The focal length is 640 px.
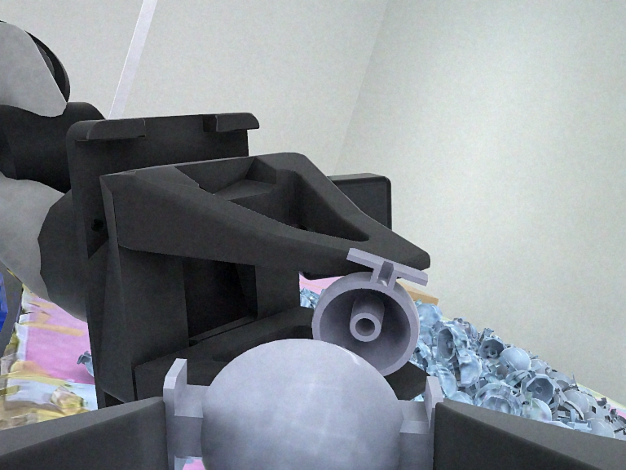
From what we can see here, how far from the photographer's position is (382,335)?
0.154m

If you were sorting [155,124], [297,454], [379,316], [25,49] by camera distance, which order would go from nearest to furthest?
[297,454] < [379,316] < [155,124] < [25,49]

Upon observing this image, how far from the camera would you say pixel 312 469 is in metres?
0.069

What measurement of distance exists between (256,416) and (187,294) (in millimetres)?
154

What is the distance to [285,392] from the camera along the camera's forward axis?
0.069 meters

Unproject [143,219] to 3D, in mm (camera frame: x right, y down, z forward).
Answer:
(-44, -4, 167)

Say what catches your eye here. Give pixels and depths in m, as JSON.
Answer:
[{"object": "grey dome cap", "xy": [346, 317], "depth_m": 0.155}]

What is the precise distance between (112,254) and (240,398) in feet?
0.418

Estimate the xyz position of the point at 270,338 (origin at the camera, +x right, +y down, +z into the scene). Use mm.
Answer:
(-13, 32, 199)

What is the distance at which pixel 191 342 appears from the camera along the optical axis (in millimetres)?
199

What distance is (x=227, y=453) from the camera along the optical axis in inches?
2.80

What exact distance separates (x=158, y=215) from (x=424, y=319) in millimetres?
353

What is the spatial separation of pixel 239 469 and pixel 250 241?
89mm

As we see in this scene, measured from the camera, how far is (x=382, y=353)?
0.495 ft

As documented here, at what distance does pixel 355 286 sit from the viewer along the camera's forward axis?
140 mm

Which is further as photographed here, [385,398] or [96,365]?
[96,365]

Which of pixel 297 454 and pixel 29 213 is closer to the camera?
pixel 297 454

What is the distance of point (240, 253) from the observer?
0.158 m
